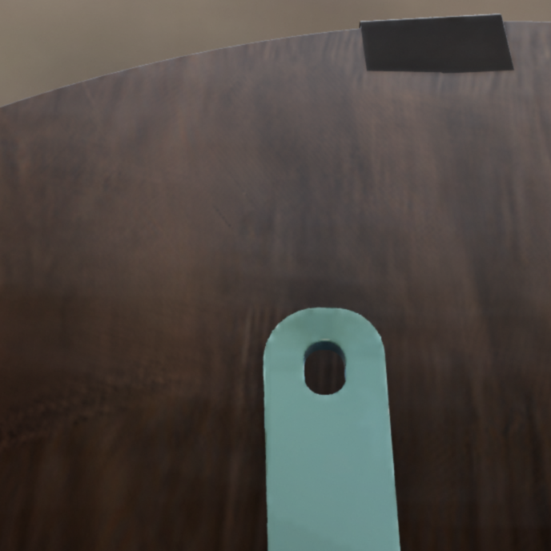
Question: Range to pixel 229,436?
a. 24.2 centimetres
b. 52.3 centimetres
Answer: a

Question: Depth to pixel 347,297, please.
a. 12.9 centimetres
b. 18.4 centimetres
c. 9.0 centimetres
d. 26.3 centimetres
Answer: d

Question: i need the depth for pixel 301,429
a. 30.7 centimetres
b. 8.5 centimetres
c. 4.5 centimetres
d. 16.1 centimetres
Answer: d

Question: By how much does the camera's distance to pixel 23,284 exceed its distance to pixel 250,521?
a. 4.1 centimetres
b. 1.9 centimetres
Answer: a

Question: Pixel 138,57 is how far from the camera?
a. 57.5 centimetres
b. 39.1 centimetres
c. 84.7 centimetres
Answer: c

